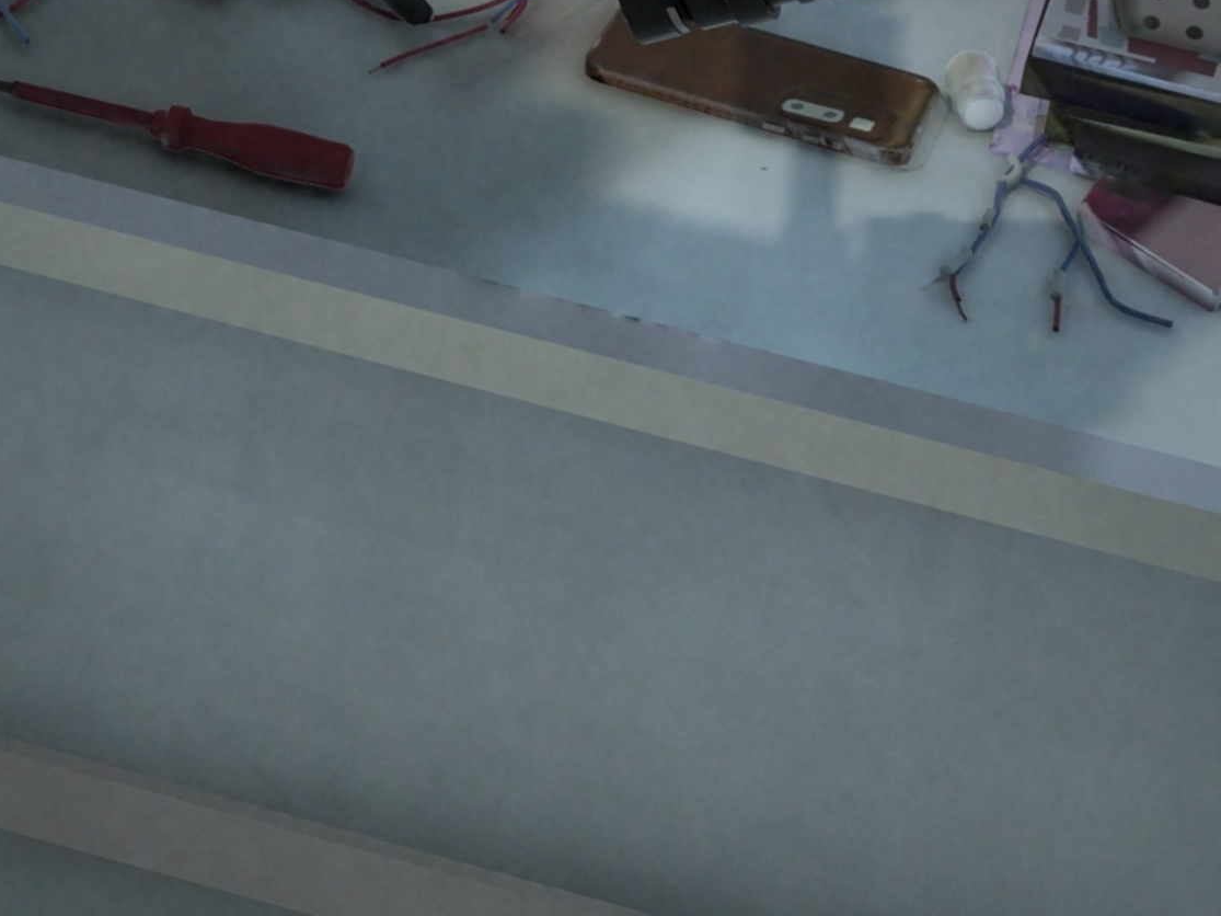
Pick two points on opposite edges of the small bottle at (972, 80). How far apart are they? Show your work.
True size ≈ 4.3 cm
Edges: (965, 50), (985, 129)
Apparent size = sqrt((985 - 965)^2 + (129 - 50)^2) = 81 px
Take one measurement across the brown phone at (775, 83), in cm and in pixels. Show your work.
True size ≈ 17.2 cm
Edges: (600, 33), (926, 127)
Apparent size = sqrt((926 - 600)^2 + (127 - 33)^2) = 339 px
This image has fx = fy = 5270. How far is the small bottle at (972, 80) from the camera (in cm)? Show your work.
Depth = focal length * true size / apparent size = 5270 * 4.3 / 81 = 279.8 cm
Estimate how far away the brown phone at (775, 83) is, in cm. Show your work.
Depth = focal length * true size / apparent size = 5270 * 17.2 / 339 = 267.4 cm
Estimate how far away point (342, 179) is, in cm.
250.3
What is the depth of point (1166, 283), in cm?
254.2
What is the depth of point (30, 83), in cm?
253.7
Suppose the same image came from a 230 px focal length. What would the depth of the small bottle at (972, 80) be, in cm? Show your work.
Depth = focal length * true size / apparent size = 230 * 4.3 / 81 = 12.2 cm
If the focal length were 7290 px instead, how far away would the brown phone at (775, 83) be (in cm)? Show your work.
Depth = focal length * true size / apparent size = 7290 * 17.2 / 339 = 369.9 cm
